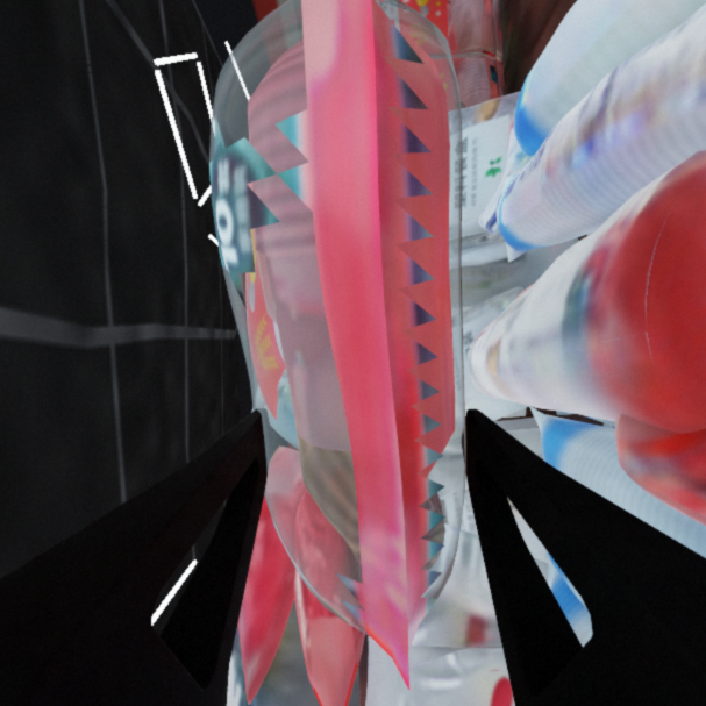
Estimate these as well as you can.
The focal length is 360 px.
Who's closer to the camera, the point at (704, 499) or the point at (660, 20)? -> the point at (704, 499)
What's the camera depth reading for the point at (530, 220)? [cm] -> ~24.5 centimeters
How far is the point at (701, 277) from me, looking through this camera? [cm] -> ~10.7 centimeters
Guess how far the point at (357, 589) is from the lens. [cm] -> ~9.3 centimeters
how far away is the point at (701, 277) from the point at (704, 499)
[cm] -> ~6.5 centimeters
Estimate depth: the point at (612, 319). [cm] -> ~11.4 centimeters
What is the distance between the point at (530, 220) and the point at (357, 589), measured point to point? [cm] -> ~24.7 centimeters
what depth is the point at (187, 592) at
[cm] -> ~8.5 centimeters
